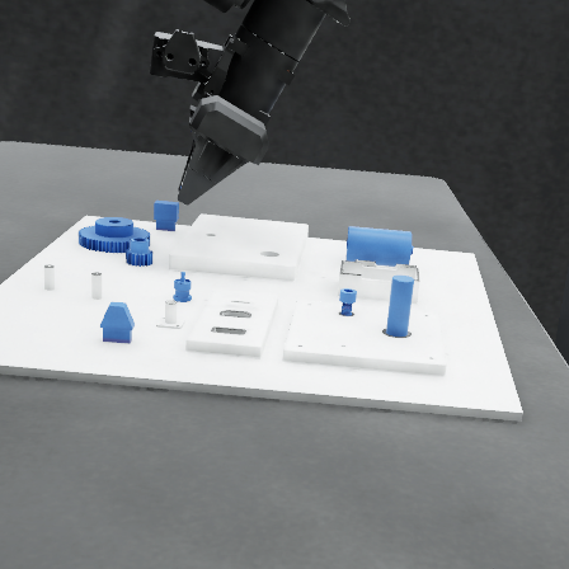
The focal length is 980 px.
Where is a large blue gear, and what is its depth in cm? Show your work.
Pixel: (117, 239)
Edge pixels: (77, 235), (149, 235)
Span in pixels = 149 − 77 = 72 px
Actual span ≈ 6.2 cm
Depth = focal length × actual span / span in pixels = 980 × 6.2 / 72 = 84.4 cm
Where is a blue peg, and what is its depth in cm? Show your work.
Pixel: (404, 283)
Edge pixels: (396, 336), (403, 275)
Span in pixels = √((403 − 396)² + (336 − 275)²) = 61 px
Actual span ≈ 4.4 cm
Depth = focal length × actual span / span in pixels = 980 × 4.4 / 61 = 70.7 cm
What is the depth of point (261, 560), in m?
0.454
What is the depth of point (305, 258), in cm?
90.5
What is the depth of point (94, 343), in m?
0.661
